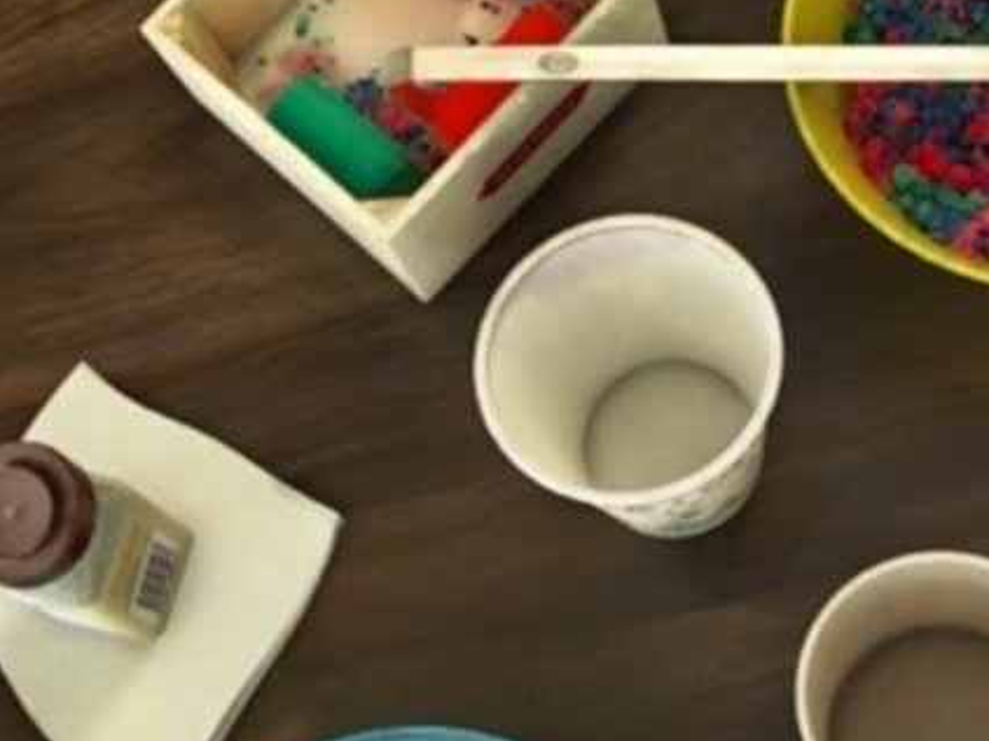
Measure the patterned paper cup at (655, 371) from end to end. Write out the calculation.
Real size ≈ 8.8 cm
Endpoints: (495, 296), (764, 423)
Size in the image = √((764 - 495)² + (423 - 296)²) = 297 px
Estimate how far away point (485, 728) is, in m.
0.68
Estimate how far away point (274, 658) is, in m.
0.70
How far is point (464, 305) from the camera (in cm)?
73.7
